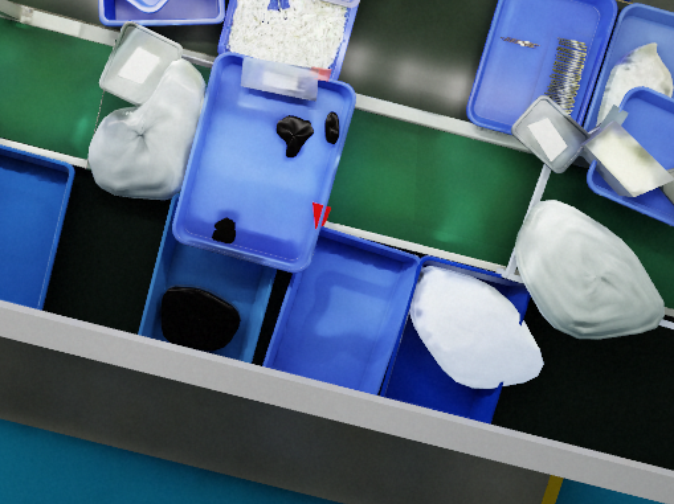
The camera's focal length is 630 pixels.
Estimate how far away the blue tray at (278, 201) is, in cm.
152.5
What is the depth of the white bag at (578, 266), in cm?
157.1
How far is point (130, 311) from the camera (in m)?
1.698
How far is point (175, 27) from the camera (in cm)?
161.3
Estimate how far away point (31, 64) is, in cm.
160.4
